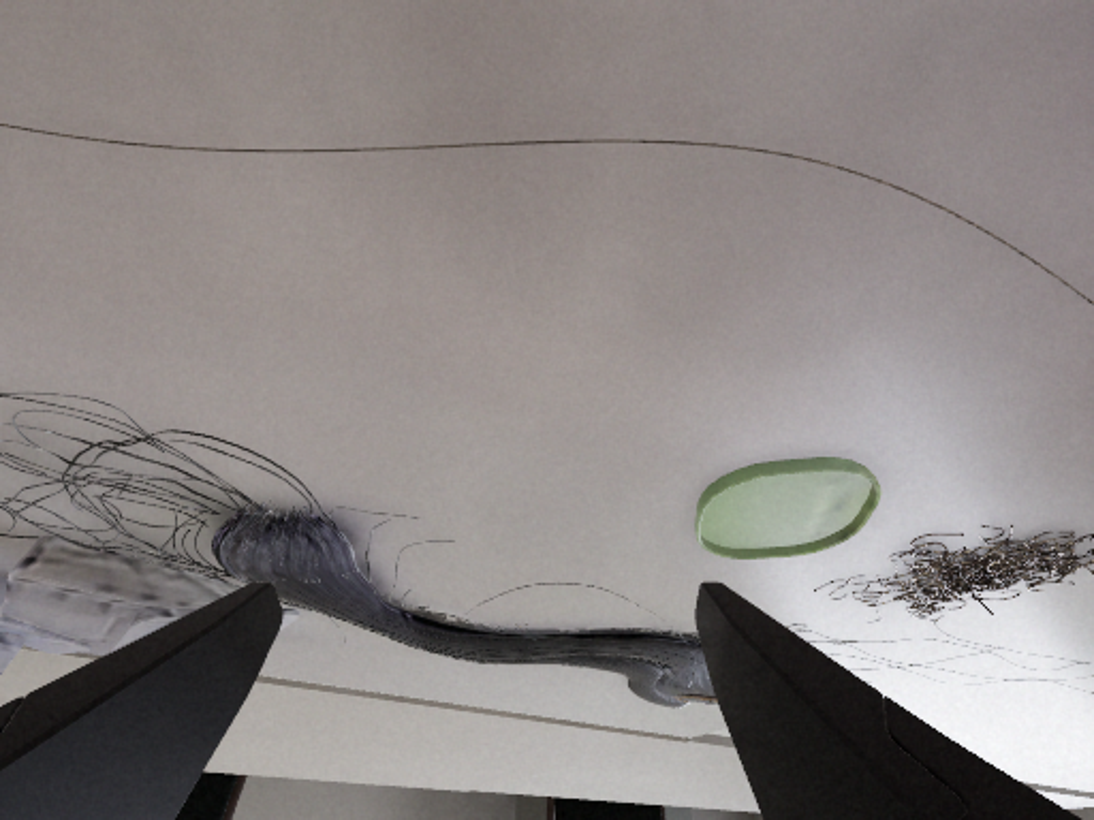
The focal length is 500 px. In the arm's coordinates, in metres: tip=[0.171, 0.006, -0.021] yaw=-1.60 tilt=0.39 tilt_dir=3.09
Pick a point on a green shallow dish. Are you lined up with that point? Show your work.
Green shallow dish: at (823, 485)
Spot straight below the gripper: (509, 366)
Gap right in the picture ≈ 0.115 m
Gap up in the picture ≈ -0.056 m
Picture right, in the arm's axes = (cos(yaw), sin(yaw)) = (cos(-1.60), sin(-1.60)) = (-0.029, -1.000)
Picture up, in the arm's axes = (-sin(yaw), cos(yaw)) = (1.000, -0.029)
Move = gap right * picture right + gap up * picture up = 0.115 * (-0.029, -1.000) + (-0.056) * (1.000, -0.029) = (-0.059, -0.113) m
Target = tip + move = (0.171, 0.006) + (-0.059, -0.113) = (0.112, -0.107) m
Length of the move = sqrt((-0.059)^2 + (-0.113)^2) = 0.127 m
Lined up (within 0.02 m)? 0.127 >= 0.02, so no
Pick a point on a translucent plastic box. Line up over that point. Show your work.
Translucent plastic box: at (103, 584)
Spot straight below the gripper: (509, 366)
Gap right in the picture ≈ -0.189 m
Gap up in the picture ≈ -0.120 m
Picture right, in the arm's axes = (cos(yaw), sin(yaw)) = (cos(-1.60), sin(-1.60)) = (-0.029, -1.000)
Picture up, in the arm's axes = (-sin(yaw), cos(yaw)) = (1.000, -0.029)
Move = gap right * picture right + gap up * picture up = -0.189 * (-0.029, -1.000) + (-0.120) * (1.000, -0.029) = (-0.115, 0.192) m
Target = tip + move = (0.171, 0.006) + (-0.115, 0.192) = (0.056, 0.198) m
Length of the move = sqrt((-0.115)^2 + 0.192^2) = 0.224 m
Lined up before moving (within 0.02 m)? 0.224 >= 0.02, so no
